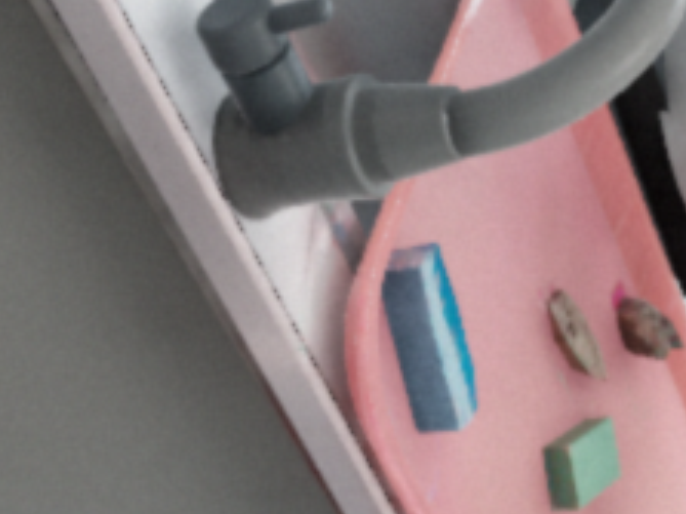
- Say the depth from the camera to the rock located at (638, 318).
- 88.6 centimetres
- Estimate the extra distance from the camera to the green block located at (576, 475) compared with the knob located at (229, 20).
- 23.4 centimetres
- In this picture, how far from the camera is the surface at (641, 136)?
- 91.7 centimetres
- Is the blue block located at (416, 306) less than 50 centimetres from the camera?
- no
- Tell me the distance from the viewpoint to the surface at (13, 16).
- 53.4 centimetres
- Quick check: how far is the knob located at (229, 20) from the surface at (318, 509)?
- 20.3 centimetres
